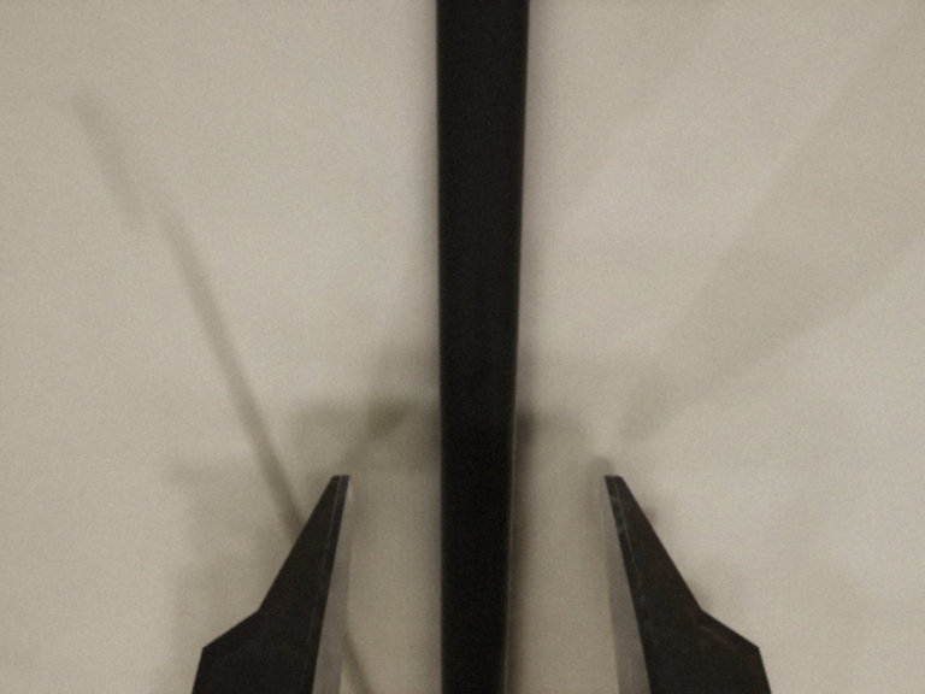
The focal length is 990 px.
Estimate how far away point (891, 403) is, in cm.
14.0
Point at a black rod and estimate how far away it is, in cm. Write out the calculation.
Pixel: (476, 236)
Opposite edges: (438, 347), (517, 347)
Apparent span = 517 - 438 = 79 px
Real span ~ 1.0 cm
Distance = focal length * real span / apparent span = 990 * 1.0 / 79 = 12.5 cm
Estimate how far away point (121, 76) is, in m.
0.12
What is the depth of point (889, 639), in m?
0.16
